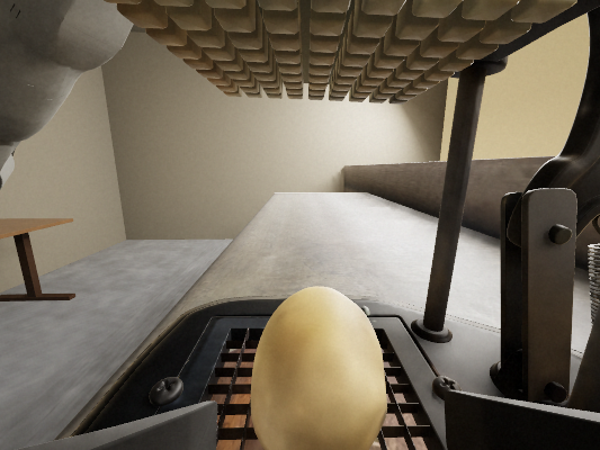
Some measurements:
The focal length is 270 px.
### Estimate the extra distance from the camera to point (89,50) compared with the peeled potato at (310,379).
Estimated 12.1 inches.

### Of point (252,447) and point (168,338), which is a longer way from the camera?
It's point (252,447).

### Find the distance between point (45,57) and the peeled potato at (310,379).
20.1 inches or so.

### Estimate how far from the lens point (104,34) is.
It's about 14.8 inches away.

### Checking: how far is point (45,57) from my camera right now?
14.2 inches.

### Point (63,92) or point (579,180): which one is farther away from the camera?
Probably point (63,92).

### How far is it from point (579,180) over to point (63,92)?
Straight line: 23.0 inches.

